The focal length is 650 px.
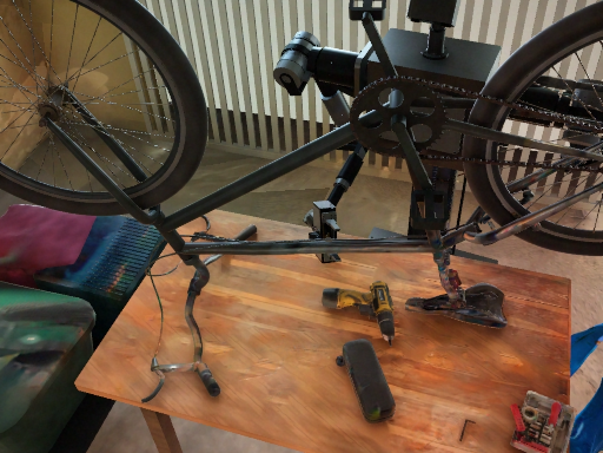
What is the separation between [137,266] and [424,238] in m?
1.00

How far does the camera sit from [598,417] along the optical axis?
174.9 cm

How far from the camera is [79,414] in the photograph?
79.24 inches

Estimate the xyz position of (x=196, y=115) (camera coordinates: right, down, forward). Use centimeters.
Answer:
(-21.6, -22.8, 133.6)

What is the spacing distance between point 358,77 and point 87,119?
690mm

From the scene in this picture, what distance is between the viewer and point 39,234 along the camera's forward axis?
2145 millimetres

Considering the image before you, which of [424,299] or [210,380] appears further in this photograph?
[424,299]

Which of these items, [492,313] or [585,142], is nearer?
[585,142]

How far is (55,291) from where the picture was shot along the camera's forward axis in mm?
2077

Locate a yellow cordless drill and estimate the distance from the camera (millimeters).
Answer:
[339, 299], 1792 millimeters

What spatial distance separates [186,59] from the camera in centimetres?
126.8

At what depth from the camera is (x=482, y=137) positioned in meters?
1.27

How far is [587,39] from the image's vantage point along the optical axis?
1145mm

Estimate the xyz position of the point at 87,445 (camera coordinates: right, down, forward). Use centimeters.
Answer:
(-63.8, 65.2, 194.9)

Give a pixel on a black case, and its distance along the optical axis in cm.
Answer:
(357, 366), 163.3 cm

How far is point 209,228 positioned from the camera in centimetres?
203.9

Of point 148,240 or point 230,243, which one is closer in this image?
point 230,243

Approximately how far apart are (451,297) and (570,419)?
1.323 feet

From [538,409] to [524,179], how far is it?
0.55 metres
